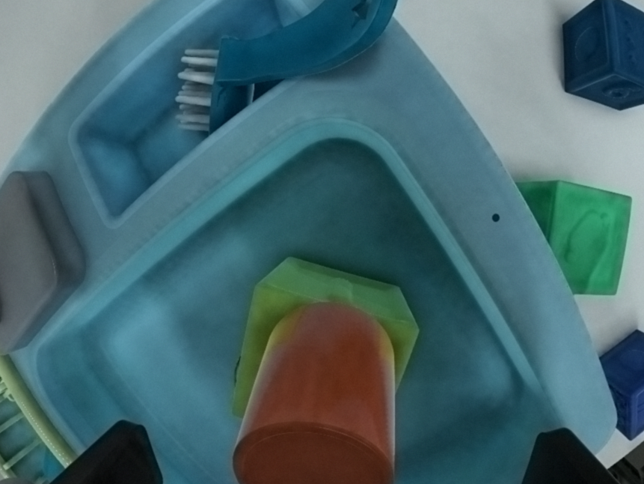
(1) Relative to my gripper, is the yellow green dish rack near (31, 411) on the left or the right?
Solution: Left
(2) Would the dark blue block near (612, 73) remain out ahead of the end effector after it moves 100 millimetres forward? Reply YES or NO.
Solution: NO
(3) what's the side-to-side gap from the fingers to the grey toy faucet near (31, 233)
Solution: Left by 108 millimetres
(4) am i left of the dark blue block near (612, 73)
Reply YES or NO.
Solution: YES
(5) Do you know how far the fingertips are from the blue scrub brush near (337, 32)?
Solution: 106 millimetres
(6) gripper-frame offset to the surface at (434, 138)?
Solution: Right by 26 millimetres / up by 76 millimetres / forward by 31 millimetres
(7) What forward advance puts the fingertips level with the grey toy faucet near (31, 233)?
Solution: 14 millimetres
